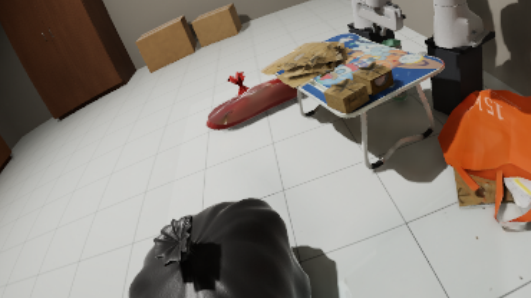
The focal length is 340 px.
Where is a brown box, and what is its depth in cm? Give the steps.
Location: (382, 80)
Edges: (367, 65), (381, 91)
Span in pixels = sqrt((381 - 367)**2 + (91 - 65)**2) = 30 px
True span ~ 8.3 cm
Distance = focal length * true span / span in pixels = 340 * 8.3 / 30 = 94.1 cm
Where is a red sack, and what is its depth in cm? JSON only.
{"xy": [251, 105], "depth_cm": 151.4}
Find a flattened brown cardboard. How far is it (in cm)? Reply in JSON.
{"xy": [307, 55], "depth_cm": 113.5}
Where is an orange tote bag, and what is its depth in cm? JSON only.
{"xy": [518, 146], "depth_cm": 81.3}
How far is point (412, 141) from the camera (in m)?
1.12
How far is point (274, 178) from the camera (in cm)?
117.3
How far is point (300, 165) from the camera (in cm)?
118.9
